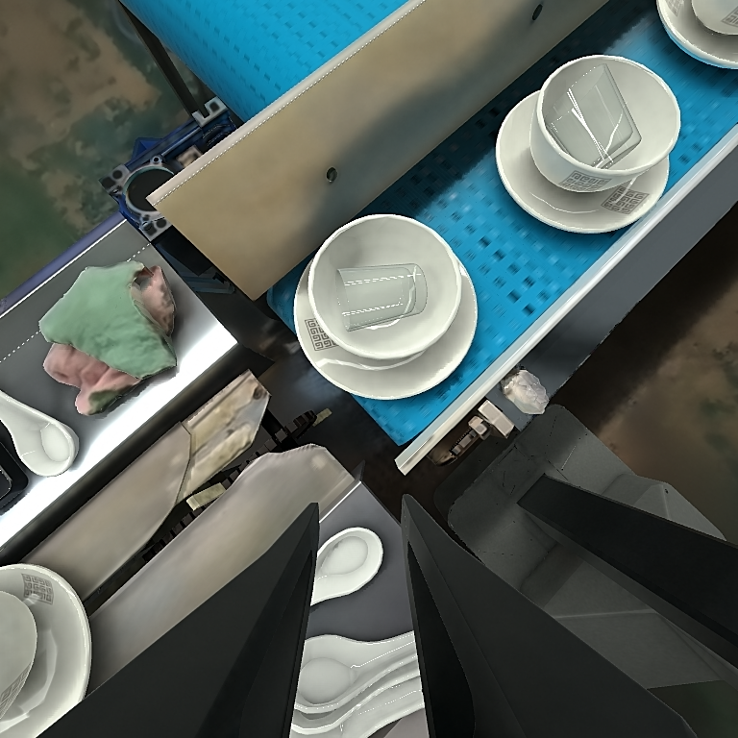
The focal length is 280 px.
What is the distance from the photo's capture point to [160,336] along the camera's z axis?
25.1 cm

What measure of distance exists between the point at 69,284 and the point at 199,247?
0.206 metres

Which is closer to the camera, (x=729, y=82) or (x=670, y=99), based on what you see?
(x=670, y=99)

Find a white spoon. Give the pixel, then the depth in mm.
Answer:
(337,578), 225 mm

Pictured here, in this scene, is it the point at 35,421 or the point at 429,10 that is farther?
the point at 35,421

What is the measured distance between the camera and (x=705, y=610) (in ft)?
1.180

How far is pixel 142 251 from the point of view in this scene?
0.289 m

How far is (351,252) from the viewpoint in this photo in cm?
23.5

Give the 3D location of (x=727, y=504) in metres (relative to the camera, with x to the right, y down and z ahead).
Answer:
(1.306, 0.495, 1.024)

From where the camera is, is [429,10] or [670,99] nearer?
[429,10]

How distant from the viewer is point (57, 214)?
4.104 ft

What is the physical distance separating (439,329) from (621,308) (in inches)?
7.21

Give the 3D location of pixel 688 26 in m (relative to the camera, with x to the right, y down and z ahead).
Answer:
(0.339, -0.364, 0.299)

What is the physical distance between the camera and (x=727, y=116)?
28.9 cm

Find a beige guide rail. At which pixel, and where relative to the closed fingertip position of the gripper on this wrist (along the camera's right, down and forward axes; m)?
[352, 105], offset (-0.008, -0.228, 0.082)

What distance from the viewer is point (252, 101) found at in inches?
13.89

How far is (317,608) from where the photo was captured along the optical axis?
229mm

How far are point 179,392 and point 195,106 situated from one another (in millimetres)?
885

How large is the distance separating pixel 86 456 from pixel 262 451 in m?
0.151

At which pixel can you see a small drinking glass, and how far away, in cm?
(397, 296), 20.5 cm
